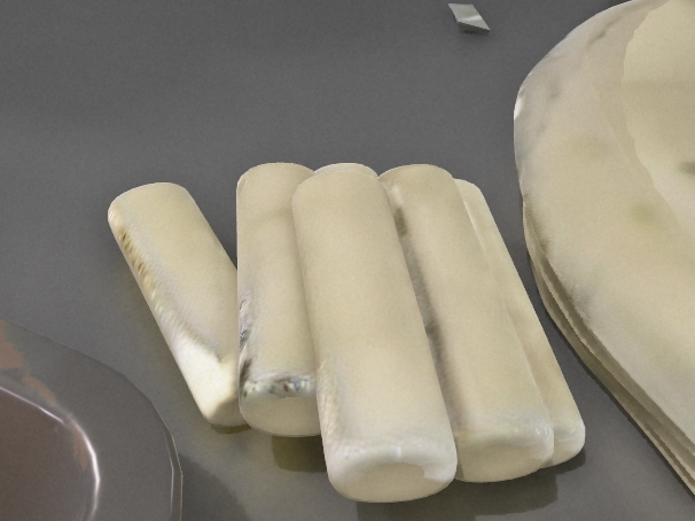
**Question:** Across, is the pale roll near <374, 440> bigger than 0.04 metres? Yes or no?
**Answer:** No.

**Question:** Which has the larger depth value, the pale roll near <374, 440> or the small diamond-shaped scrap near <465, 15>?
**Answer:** The small diamond-shaped scrap.

